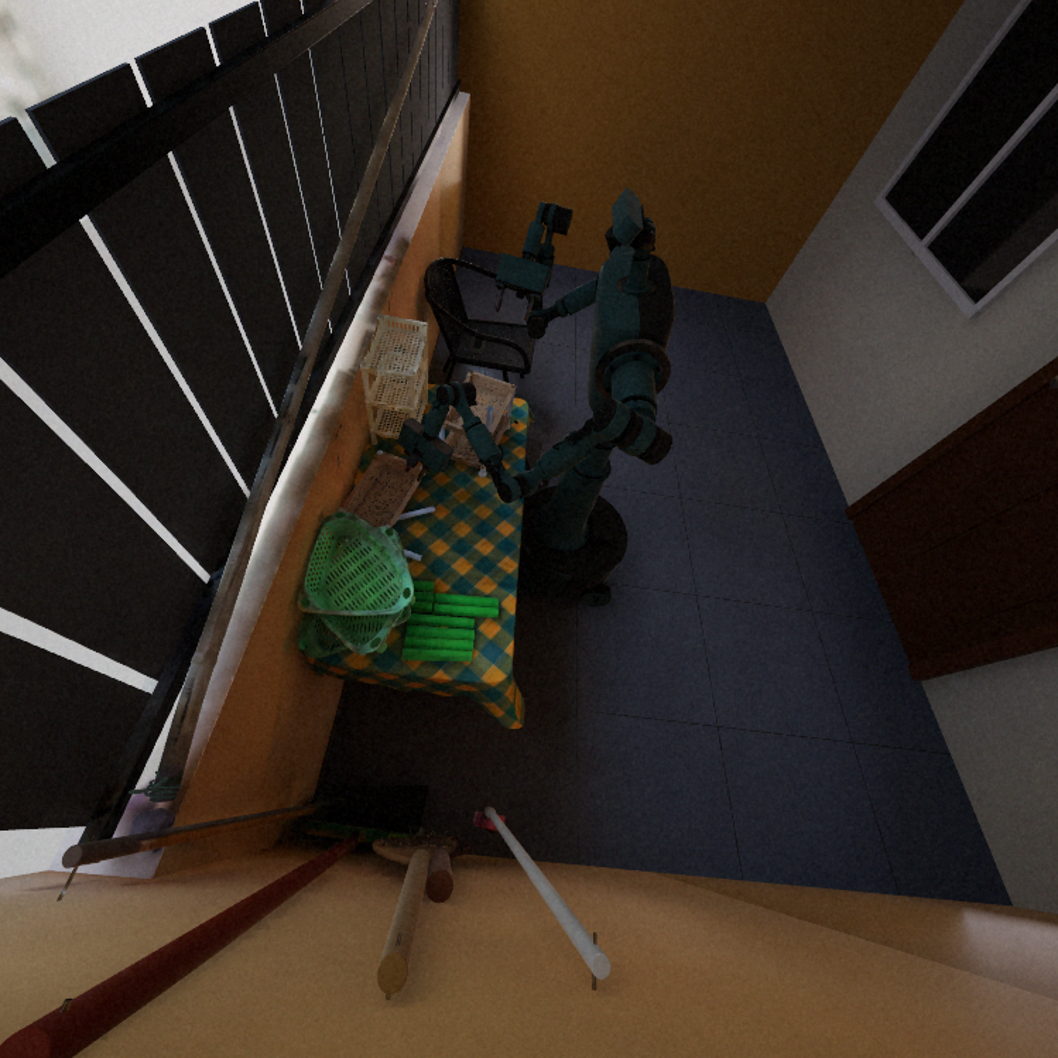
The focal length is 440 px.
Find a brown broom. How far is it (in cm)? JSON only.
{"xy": [404, 921], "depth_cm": 42.8}
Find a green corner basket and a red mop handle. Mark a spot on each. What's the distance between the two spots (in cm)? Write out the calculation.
Green corner basket: pixel (358, 526), depth ≈ 116.4 cm
Red mop handle: pixel (168, 962), depth ≈ 33.0 cm
Offset in the image plane ≈ 38.4 cm
Depth offset = 116.4 - 33.0 = 83.4 cm
Total distance = √(offset in the image plane² + depth offset²) = √(38.4² + 83.4²) = 91.8 cm
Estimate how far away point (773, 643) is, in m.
2.050
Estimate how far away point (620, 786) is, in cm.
165.4
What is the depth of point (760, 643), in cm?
204.1
